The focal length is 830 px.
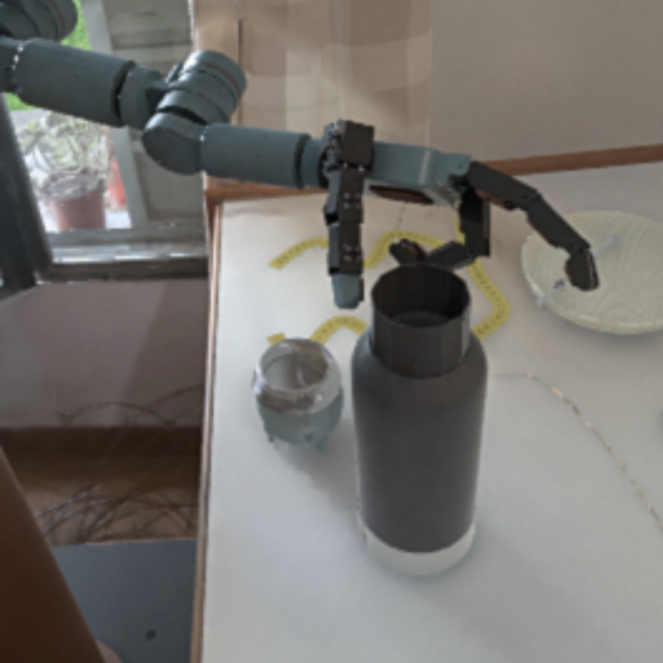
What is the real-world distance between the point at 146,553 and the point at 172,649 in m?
0.15

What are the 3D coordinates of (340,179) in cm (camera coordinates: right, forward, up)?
(0.6, 58.6, 11.0)

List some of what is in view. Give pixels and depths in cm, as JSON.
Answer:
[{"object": "small round cup", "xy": [285, 372], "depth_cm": 75.7}, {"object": "dark grey thermos", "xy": [408, 511], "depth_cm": 61.9}, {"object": "potted plant", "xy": [76, 184], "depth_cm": 134.3}]

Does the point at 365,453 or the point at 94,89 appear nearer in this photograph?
the point at 365,453

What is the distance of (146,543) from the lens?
1.21 meters

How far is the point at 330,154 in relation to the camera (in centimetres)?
59.9

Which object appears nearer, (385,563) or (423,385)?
(423,385)

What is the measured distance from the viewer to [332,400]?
72.9 centimetres

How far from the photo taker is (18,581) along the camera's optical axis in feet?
2.50

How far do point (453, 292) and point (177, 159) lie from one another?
0.31 m

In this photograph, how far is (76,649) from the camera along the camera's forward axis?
2.952 ft

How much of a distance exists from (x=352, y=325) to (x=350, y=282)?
0.29 m

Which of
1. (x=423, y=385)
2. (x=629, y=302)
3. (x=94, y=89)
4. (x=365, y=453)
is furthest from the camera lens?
(x=629, y=302)

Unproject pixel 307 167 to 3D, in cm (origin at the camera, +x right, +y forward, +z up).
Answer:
(-2.0, 66.8, 13.6)

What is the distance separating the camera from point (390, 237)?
3.213 ft

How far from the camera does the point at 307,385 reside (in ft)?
2.45

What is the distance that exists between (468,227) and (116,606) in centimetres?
78.1

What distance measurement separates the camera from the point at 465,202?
65.0 centimetres
